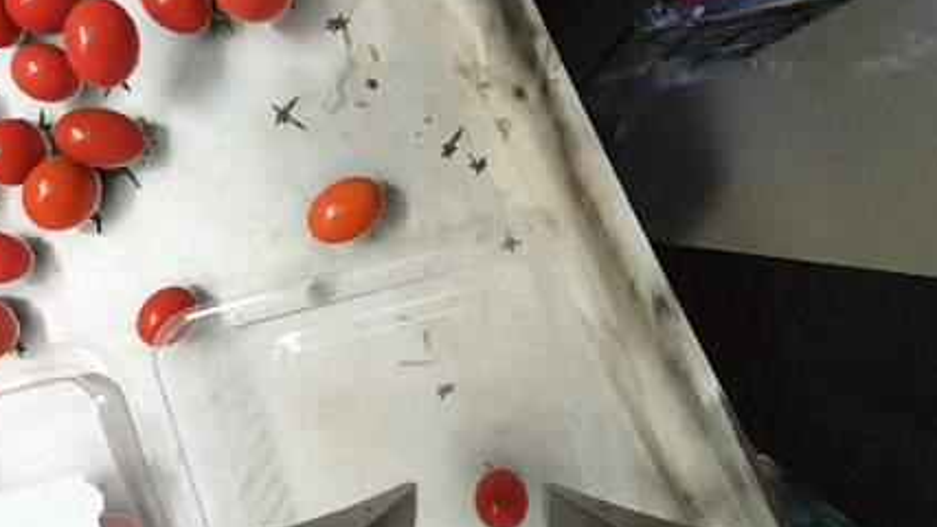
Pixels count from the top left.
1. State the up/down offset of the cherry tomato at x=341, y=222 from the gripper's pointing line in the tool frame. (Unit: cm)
up by 9.7 centimeters
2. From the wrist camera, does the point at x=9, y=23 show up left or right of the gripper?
left
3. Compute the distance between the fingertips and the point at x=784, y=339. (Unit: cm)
about 33.9 centimeters
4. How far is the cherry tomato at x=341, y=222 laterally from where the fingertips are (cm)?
left by 5.7 centimeters
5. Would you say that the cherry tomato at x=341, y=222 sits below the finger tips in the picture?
nope
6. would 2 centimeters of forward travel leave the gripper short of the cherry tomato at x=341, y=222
yep
